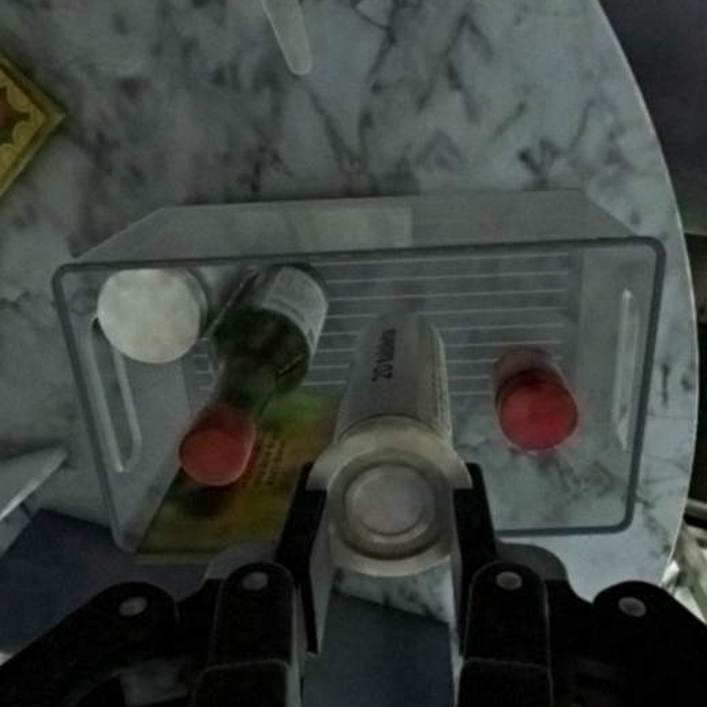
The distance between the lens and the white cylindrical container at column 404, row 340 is 19.6 cm.
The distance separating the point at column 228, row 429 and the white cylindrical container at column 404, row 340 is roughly 9.2 cm.
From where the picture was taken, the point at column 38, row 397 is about 47.4 cm away.
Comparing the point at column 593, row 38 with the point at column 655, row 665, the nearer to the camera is the point at column 655, row 665.
